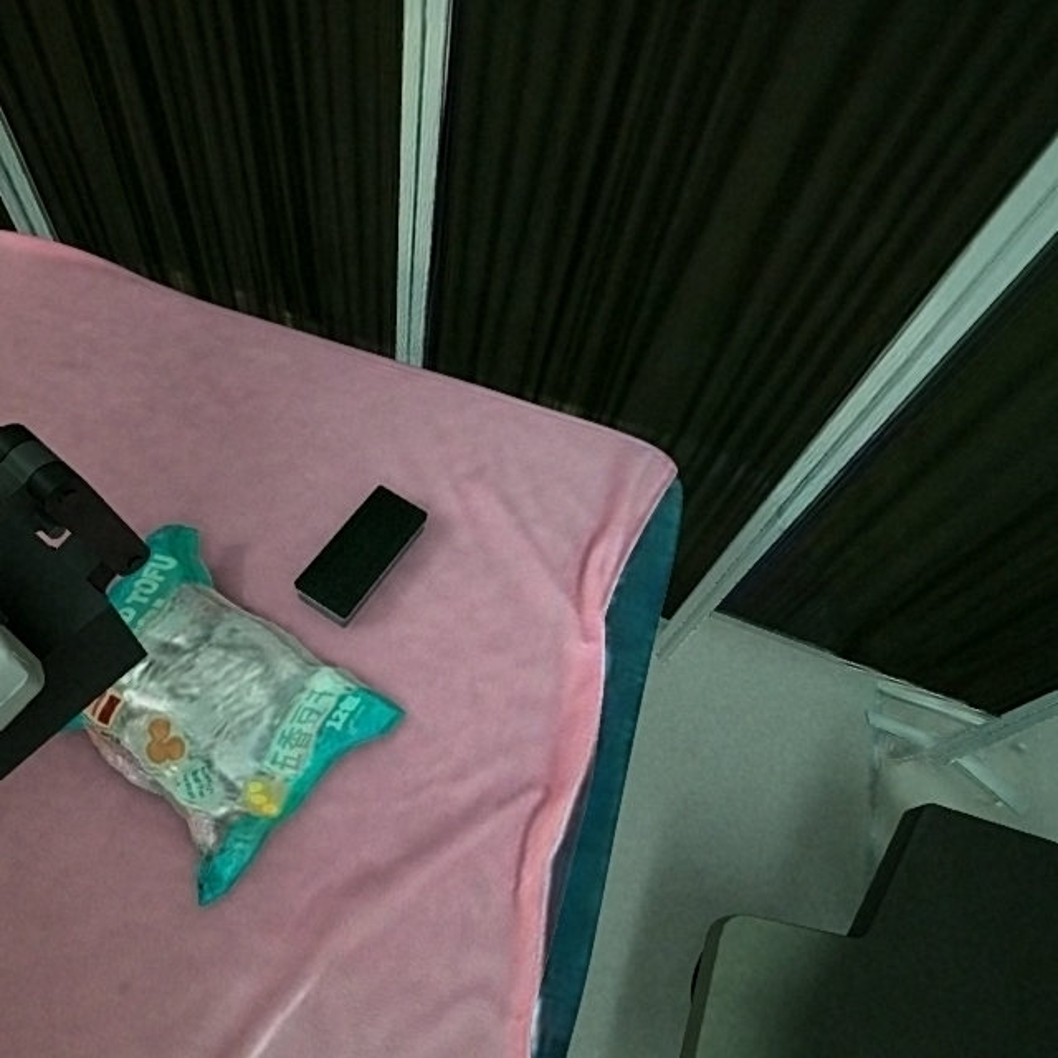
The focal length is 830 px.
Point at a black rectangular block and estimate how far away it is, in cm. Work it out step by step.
Position in the image: (362, 566)
Opposite edges: (315, 610), (405, 499)
Size in the image = sqrt((405 - 315)^2 + (610 - 499)^2) = 143 px
True size: about 11.4 cm
Depth = focal length * true size / size in the image = 830 * 11.4 / 143 = 66.2 cm
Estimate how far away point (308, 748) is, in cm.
58.2
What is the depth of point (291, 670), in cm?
60.0
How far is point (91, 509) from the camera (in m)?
0.23
